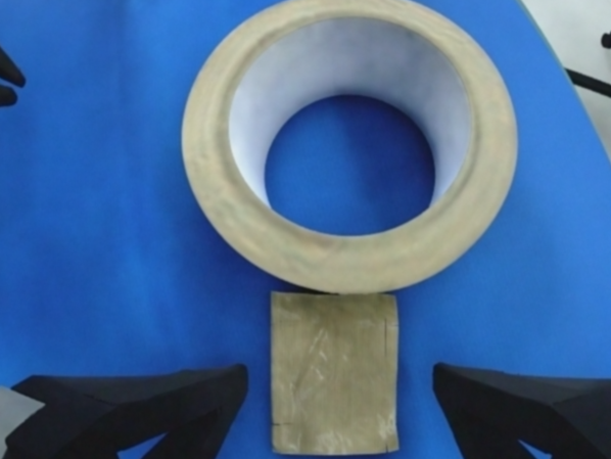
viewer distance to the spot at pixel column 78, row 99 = 0.188 metres
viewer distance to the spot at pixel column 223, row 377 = 0.112 metres
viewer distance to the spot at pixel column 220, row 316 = 0.157 metres
